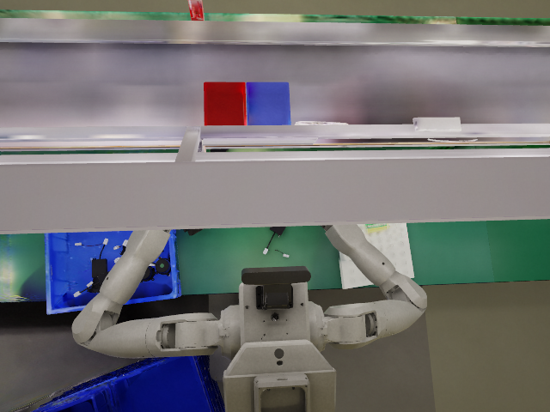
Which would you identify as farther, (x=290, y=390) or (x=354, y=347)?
(x=354, y=347)

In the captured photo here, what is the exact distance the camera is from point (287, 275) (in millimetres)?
1107

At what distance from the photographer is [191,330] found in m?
1.209

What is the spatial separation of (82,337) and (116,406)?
60.0 cm

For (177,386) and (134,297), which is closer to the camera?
(134,297)

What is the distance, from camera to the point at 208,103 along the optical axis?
1404mm

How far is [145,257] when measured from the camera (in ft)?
4.794

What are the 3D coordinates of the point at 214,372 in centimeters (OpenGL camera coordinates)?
(-29.9, -82.1, -217.8)

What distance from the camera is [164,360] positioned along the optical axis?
1.865 m

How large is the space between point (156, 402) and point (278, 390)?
1153 mm

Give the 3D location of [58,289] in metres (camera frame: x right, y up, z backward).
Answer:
(-0.839, -0.324, -1.705)

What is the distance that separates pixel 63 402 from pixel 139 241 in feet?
2.888

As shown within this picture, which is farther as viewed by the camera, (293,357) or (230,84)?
(230,84)

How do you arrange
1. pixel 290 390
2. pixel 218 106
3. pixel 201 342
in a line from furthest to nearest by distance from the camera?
pixel 218 106
pixel 201 342
pixel 290 390

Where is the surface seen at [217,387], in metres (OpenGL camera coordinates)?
(-0.324, -1.029, -2.498)

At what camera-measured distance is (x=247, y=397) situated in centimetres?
105.3

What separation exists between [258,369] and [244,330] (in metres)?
0.121

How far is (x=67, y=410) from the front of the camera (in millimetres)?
1792

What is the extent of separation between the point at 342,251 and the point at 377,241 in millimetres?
314

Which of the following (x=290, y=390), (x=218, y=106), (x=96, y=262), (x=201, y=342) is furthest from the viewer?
(x=96, y=262)

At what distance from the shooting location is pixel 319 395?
106.9 centimetres

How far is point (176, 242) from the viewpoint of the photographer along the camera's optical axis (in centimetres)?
187.0

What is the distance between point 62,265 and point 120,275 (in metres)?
0.491
